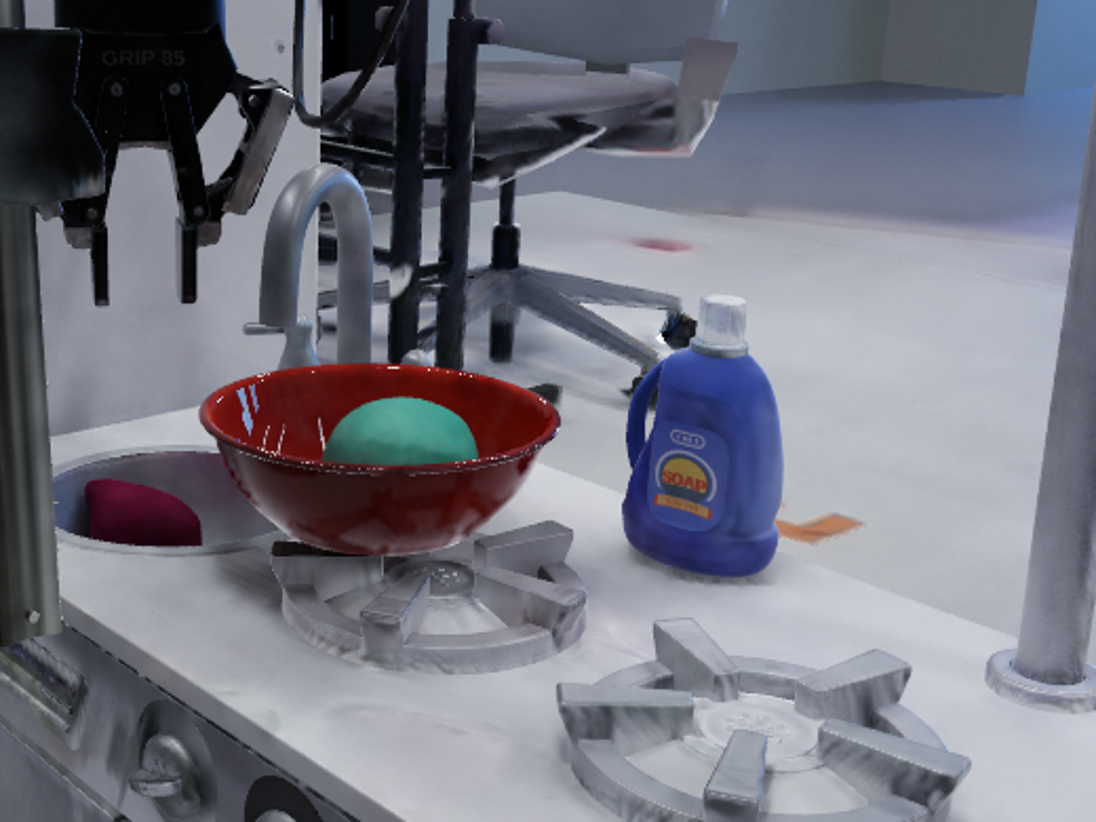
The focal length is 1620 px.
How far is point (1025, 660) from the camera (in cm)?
62.9
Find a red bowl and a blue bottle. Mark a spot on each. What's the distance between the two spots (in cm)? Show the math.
Red bowl: at (258, 428), depth ≈ 75.7 cm
Blue bottle: at (715, 460), depth ≈ 71.8 cm
Difference across the image ≈ 20.4 cm
Depth difference = 75.7 - 71.8 = 3.9 cm
Distance = √(difference across the image² + depth difference²) = √(20.4² + 3.9²) = 20.8 cm
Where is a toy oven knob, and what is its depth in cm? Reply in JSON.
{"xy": [169, 789], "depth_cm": 64.3}
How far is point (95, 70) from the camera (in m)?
0.710
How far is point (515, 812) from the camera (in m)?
0.542
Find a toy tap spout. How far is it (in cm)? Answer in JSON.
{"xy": [334, 180], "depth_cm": 82.1}
